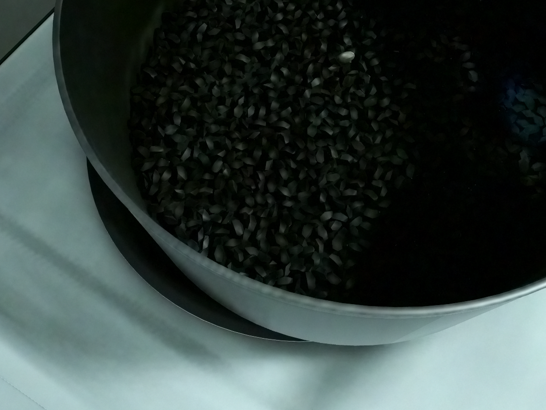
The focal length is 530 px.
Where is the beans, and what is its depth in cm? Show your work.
Position in the image: (322, 164)
Opposite edges: (154, 49), (529, 194)
Apparent size = √((529 − 154)² + (194 − 49)²) = 402 px
Real size ≈ 20.4 cm
Depth = focal length × real size / apparent size = 530 × 20.4 / 402 = 26.9 cm
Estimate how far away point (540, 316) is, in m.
0.255
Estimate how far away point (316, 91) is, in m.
0.287
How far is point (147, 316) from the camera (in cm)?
25.4
